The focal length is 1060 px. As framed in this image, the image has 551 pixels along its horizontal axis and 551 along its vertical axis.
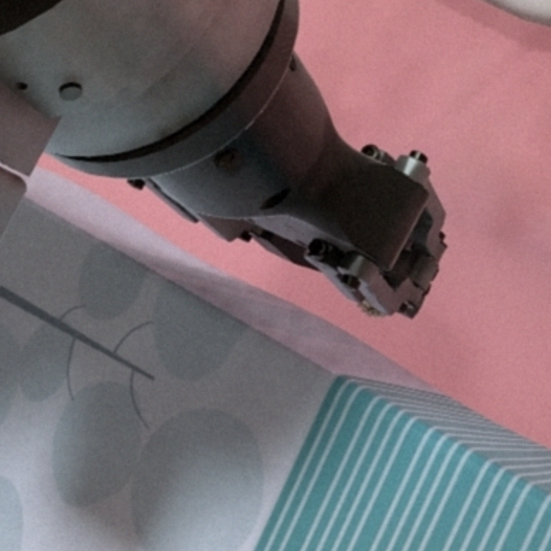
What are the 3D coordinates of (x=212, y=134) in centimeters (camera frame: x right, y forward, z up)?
(-1.3, 21.7, 2.9)

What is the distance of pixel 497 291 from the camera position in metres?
0.40

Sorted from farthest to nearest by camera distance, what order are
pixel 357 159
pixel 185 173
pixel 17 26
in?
1. pixel 357 159
2. pixel 185 173
3. pixel 17 26

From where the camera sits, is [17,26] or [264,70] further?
[264,70]

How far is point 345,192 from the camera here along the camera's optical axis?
0.910 ft

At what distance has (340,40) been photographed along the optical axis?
0.44 meters

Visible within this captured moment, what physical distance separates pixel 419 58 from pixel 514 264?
0.09 meters

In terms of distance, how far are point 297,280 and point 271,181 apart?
17.4 centimetres

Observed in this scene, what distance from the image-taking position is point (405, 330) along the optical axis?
1.355 feet

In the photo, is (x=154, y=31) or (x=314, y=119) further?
(x=314, y=119)

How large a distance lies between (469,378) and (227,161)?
18.7 cm

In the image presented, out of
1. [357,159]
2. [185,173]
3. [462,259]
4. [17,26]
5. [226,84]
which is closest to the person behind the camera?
[17,26]

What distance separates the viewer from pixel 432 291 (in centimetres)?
41.1

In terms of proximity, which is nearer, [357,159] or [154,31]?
[154,31]

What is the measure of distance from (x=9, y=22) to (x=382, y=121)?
27.6 centimetres

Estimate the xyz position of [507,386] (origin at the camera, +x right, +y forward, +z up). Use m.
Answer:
(0.087, 0.393, -0.042)

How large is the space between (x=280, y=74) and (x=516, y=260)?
201mm

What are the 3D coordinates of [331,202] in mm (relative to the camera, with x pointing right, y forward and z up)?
(15, 277, 19)

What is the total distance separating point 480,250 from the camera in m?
0.41

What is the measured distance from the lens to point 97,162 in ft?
0.72

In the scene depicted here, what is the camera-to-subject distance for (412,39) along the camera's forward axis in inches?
16.91

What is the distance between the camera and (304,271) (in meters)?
0.43

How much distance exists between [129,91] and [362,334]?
0.24m
